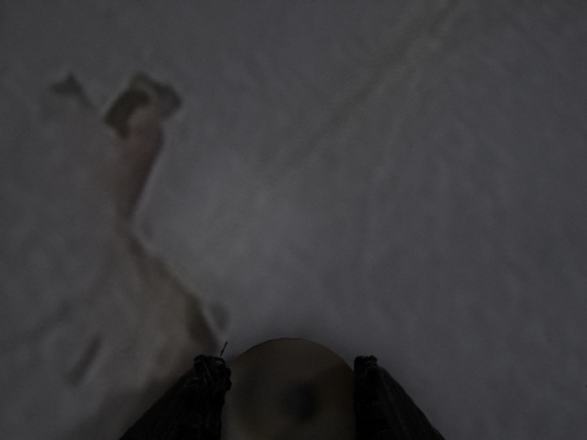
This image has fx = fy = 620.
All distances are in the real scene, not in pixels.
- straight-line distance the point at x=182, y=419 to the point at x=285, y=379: 2.7 cm.
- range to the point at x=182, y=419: 7.3 cm.
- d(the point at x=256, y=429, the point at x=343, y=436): 1.3 cm.
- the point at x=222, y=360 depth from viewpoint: 9.4 cm.
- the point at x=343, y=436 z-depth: 9.2 cm.
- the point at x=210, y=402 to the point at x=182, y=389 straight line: 0.4 cm.
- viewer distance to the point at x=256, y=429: 9.3 cm.
